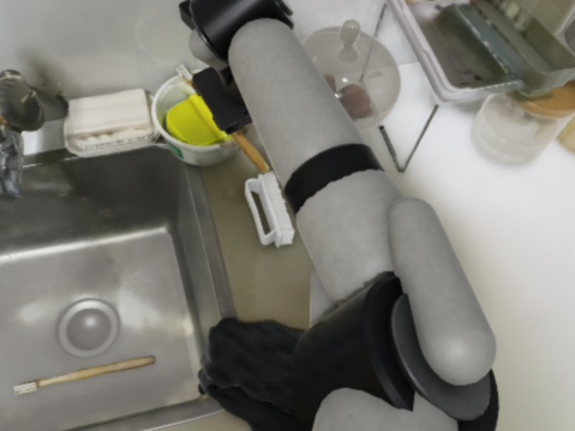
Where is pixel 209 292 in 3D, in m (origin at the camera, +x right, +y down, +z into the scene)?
(-0.096, 0.094, 0.673)

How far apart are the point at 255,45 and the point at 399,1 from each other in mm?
347

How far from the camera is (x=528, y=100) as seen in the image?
658 mm

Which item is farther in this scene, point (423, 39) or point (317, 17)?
point (317, 17)

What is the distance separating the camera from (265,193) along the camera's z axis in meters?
0.666

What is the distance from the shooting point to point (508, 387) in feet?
2.044

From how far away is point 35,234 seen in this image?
808 millimetres

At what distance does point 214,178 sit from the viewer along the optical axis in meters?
0.710

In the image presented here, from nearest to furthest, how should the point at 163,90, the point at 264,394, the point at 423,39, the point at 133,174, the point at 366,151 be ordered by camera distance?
the point at 366,151, the point at 264,394, the point at 423,39, the point at 163,90, the point at 133,174

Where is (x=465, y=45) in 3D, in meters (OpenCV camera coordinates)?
(0.212, -0.203, 0.667)

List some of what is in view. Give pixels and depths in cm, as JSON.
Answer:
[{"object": "wooden toothbrush", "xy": [257, 160], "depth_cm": 65.1}, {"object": "dark grey-green tray", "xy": [543, 59], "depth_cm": 63.0}]

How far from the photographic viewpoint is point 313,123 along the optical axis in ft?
1.122

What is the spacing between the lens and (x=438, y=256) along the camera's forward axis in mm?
279

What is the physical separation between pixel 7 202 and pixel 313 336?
43.2 cm

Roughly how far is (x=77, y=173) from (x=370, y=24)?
0.440m

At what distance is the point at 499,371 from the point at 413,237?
0.413m

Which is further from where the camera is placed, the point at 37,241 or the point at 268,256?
the point at 37,241

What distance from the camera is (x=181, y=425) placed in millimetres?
567
